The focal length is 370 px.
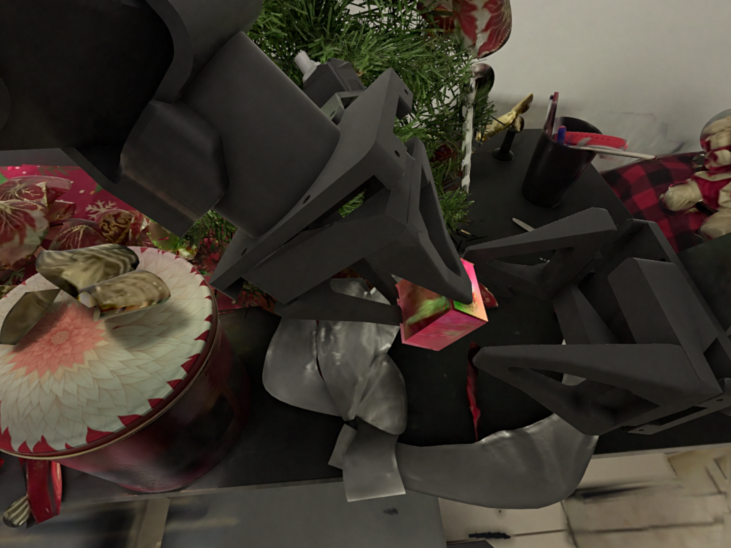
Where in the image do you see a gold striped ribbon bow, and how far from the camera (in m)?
(107, 266), 0.253 m

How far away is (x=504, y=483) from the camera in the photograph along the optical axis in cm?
34.8

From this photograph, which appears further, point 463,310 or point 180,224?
point 463,310

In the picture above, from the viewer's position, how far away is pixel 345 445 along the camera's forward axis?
352mm

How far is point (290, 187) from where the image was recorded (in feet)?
0.407

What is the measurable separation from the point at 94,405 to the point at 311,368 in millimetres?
204

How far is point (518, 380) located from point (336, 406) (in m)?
0.242

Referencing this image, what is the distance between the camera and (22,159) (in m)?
0.637

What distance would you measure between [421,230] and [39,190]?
0.526 metres

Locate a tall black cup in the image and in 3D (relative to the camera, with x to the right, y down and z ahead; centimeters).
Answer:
(559, 148), at (27.8, -18.1, 53.1)

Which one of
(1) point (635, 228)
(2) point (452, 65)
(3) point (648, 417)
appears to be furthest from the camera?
(2) point (452, 65)

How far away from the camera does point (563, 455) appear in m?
0.368

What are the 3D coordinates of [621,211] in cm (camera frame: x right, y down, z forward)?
(42.9, -10.5, 61.9)

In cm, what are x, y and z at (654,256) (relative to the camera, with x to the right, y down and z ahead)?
(15.5, -0.9, 19.8)

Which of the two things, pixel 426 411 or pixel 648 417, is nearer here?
pixel 648 417

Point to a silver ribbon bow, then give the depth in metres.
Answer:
[369, 401], 0.372 metres

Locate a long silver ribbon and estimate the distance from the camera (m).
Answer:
(523, 477), 0.353 m

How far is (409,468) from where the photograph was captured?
0.348 metres

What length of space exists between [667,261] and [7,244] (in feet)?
1.648

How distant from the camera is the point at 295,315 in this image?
16.6cm

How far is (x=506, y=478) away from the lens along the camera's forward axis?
0.351m
